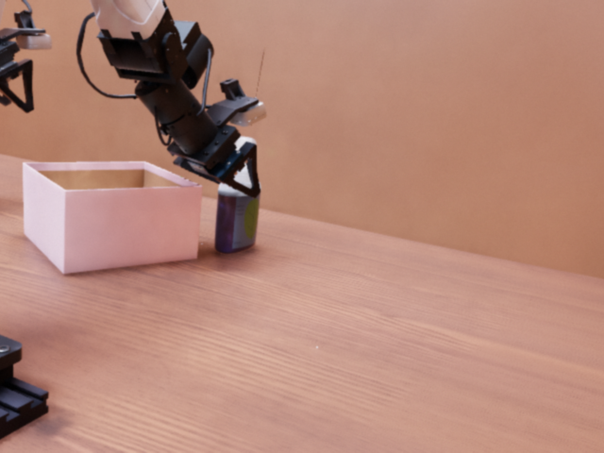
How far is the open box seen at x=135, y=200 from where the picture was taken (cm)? 74.9
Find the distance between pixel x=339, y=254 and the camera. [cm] 93.2
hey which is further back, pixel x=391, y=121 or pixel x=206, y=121 pixel x=391, y=121
